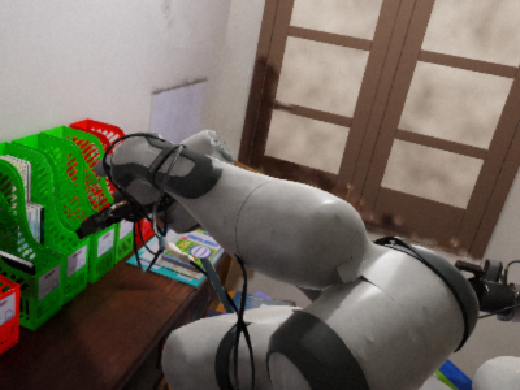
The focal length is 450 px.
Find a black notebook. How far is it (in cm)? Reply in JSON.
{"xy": [26, 263], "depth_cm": 86.0}
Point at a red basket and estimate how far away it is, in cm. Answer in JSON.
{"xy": [1, 313], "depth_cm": 80.2}
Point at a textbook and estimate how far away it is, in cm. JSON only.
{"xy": [178, 277], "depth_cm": 112.6}
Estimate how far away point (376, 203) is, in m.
2.09
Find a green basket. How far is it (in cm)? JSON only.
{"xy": [77, 267], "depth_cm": 98.7}
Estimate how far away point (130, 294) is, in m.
1.05
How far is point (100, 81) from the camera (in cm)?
131.2
